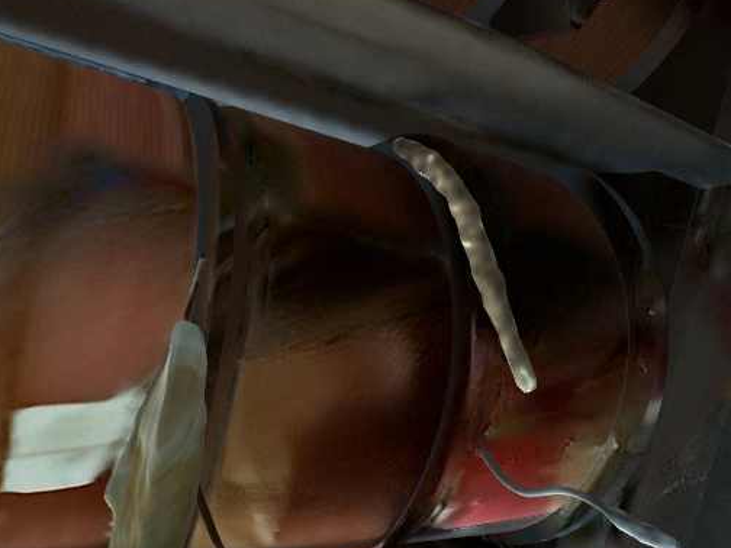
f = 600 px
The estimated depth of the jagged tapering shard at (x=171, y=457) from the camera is 0.148 metres.
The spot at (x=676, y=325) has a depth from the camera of 0.326 metres.
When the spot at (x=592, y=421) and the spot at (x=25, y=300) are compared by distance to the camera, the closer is the spot at (x=25, y=300).
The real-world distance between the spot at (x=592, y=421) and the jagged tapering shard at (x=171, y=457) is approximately 0.200 metres.
